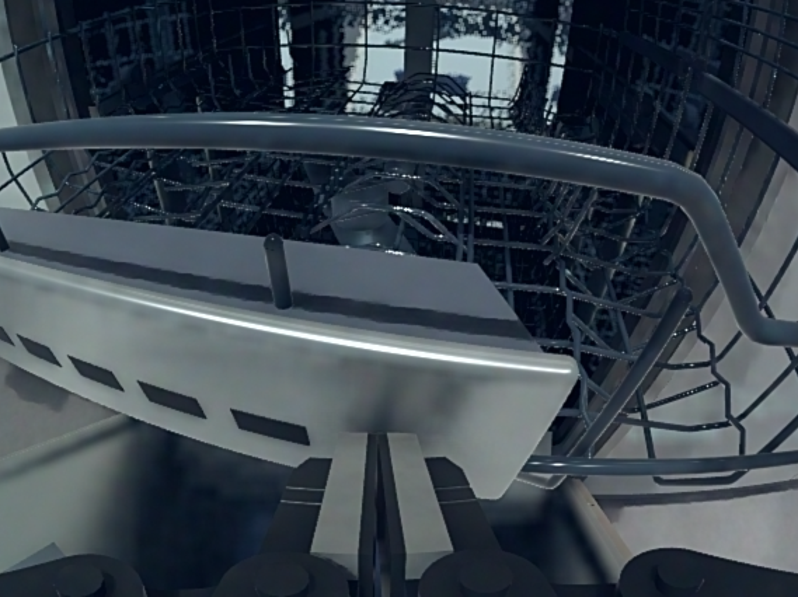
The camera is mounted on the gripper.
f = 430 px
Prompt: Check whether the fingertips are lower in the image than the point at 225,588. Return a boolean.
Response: False.

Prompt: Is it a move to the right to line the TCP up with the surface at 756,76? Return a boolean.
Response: true

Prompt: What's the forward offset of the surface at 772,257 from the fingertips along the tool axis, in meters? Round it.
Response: About 0.16 m, forward only.

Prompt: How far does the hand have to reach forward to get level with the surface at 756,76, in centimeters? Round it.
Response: 12 cm along the approach axis.

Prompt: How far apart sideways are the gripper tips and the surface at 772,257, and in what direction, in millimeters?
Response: Around 298 mm right.

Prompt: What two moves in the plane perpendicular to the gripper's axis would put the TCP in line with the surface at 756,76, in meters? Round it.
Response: Move the gripper 0.26 m right and 0.16 m up.

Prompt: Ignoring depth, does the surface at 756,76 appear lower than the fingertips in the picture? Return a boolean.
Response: False.

